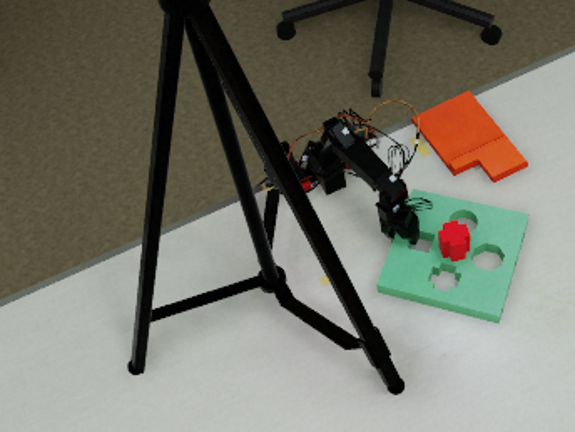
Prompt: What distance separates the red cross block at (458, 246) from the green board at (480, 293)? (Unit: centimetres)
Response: It's about 7 centimeters.

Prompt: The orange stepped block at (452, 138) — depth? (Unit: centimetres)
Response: Close to 140 centimeters.

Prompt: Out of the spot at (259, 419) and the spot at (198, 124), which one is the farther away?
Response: It would be the spot at (198, 124).

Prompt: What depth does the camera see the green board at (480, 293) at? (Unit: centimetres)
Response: It's about 123 centimeters away.

